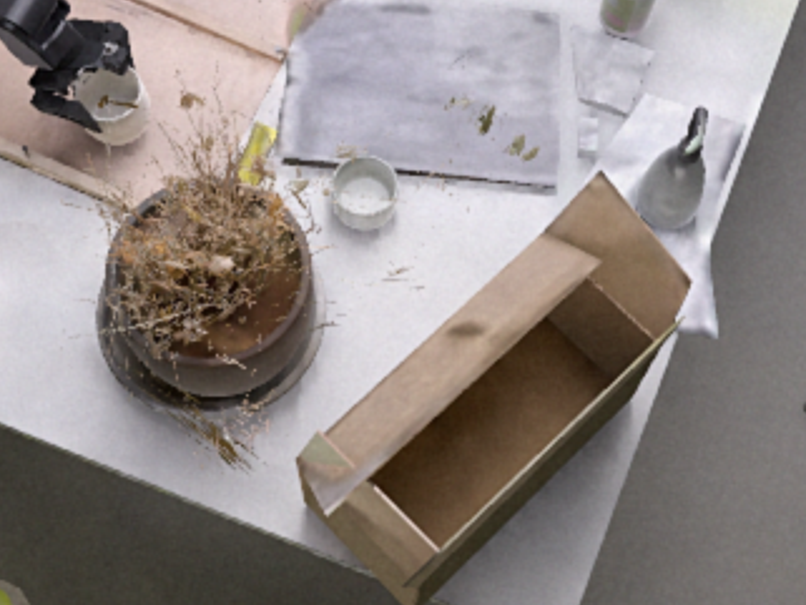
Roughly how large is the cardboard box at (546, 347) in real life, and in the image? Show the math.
Physical size ≈ 47.8 cm
Endpoints: (344, 542), (660, 238)
Apparent size = sqrt((660 - 344)^2 + (542 - 238)^2) = 438 px
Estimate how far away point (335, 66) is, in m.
1.995
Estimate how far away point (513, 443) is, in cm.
183.7
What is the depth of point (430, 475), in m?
1.814
